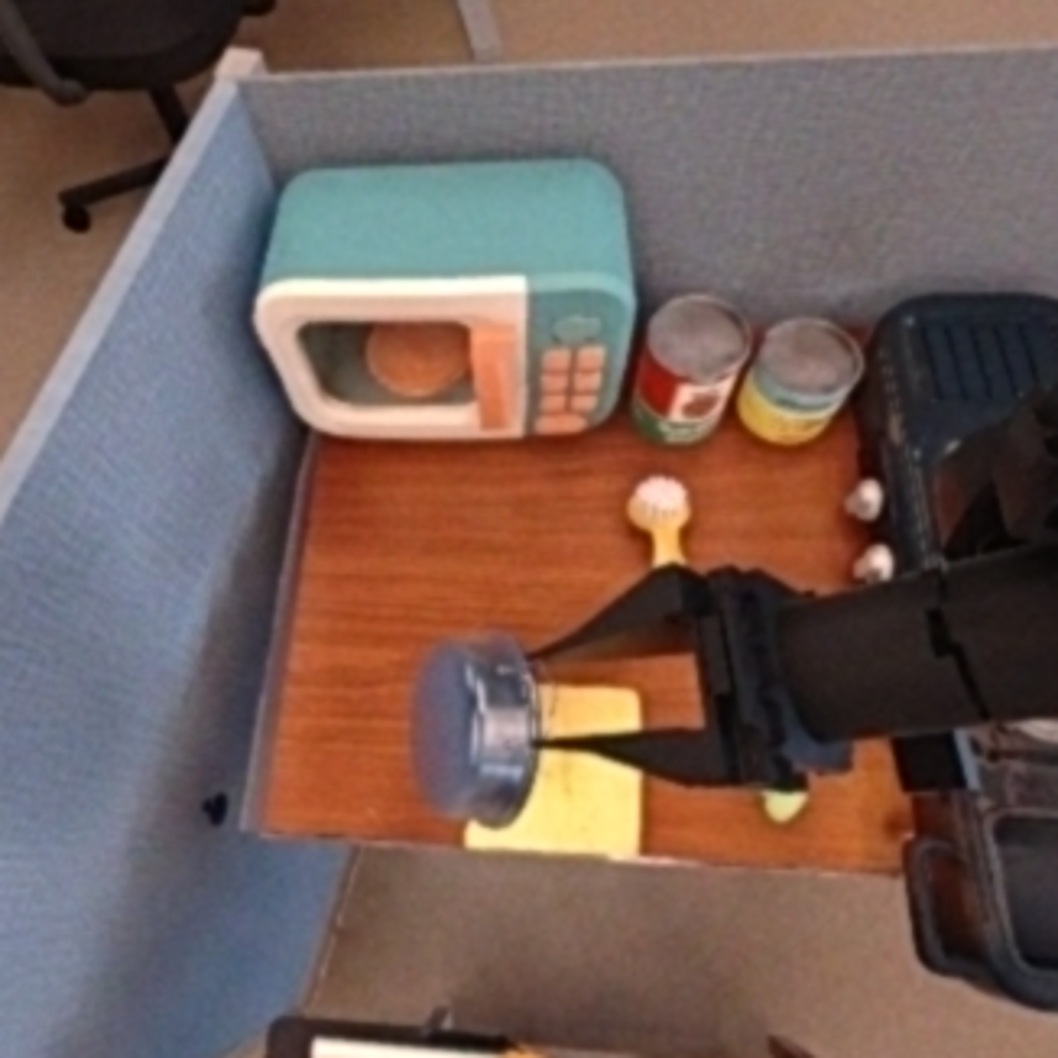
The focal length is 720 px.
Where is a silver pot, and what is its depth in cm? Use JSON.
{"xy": [455, 696], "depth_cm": 33.5}
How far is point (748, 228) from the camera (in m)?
0.491
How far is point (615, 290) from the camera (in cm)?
41.0
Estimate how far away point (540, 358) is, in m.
0.461
